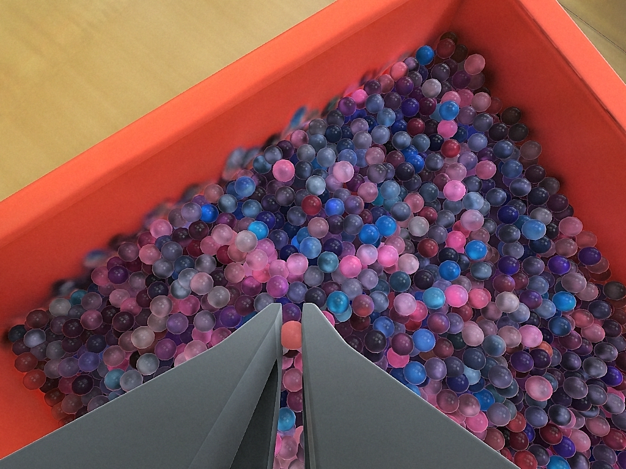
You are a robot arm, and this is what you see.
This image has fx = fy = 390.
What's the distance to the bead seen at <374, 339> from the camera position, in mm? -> 122 mm
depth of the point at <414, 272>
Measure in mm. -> 136 mm
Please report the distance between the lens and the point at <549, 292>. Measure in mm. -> 155 mm
